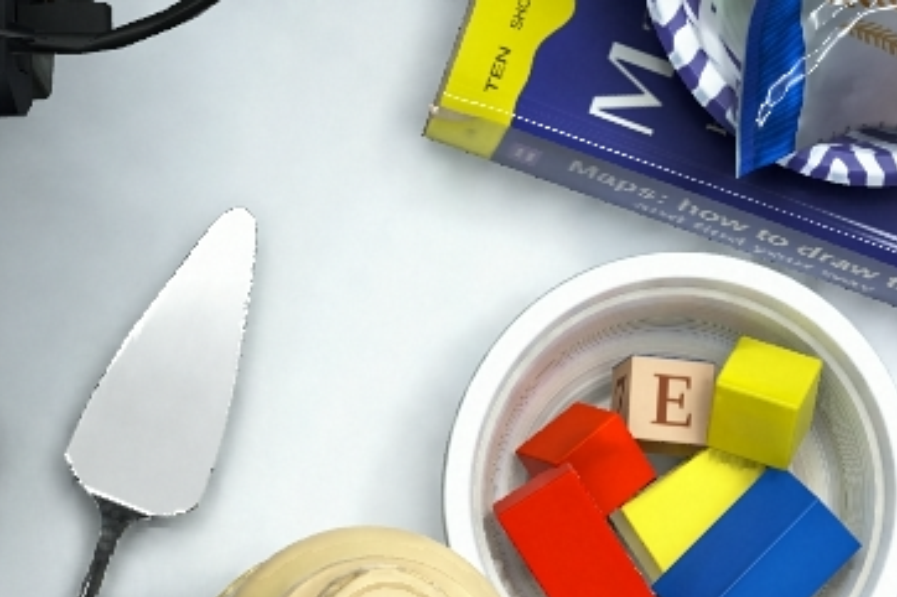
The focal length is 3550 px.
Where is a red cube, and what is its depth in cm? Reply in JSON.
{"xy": [618, 464], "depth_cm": 115.8}
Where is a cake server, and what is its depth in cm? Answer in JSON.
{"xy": [196, 323], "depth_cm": 116.8}
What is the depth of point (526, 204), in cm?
119.7
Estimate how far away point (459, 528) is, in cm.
112.7
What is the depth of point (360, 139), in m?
1.188
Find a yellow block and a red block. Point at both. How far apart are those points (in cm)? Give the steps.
Yellow block: pixel (771, 412), depth ≈ 114.3 cm
Red block: pixel (551, 548), depth ≈ 113.5 cm
Gap across the image ≈ 8.3 cm
Depth gap = 114.3 - 113.5 = 0.8 cm
Straight-line distance = sqrt(gap across the image^2 + depth gap^2) = sqrt(8.3^2 + 0.8^2) = 8.3 cm
